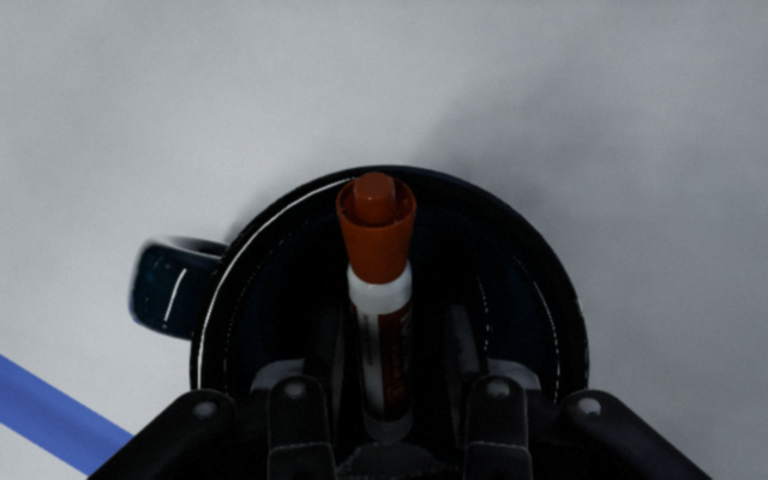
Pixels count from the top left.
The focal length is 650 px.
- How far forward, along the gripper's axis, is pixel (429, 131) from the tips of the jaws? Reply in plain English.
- To be level with pixel (429, 131), the gripper must still advance 93 mm.
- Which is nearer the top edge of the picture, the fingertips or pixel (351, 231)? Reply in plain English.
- Pixel (351, 231) is closer to the top edge than the fingertips.
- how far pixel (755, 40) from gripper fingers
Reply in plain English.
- Measured from the fingertips, pixel (755, 40) is 191 mm away.
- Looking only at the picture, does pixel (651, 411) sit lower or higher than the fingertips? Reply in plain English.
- Pixel (651, 411) is lower in the picture.
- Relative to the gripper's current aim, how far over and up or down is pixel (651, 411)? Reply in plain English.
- To line the gripper up with pixel (651, 411), it should move 103 mm to the right and 69 mm down.
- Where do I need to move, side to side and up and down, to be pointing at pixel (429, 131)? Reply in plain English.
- Centering the claw on pixel (429, 131) means moving it 15 mm to the right and 32 mm up.
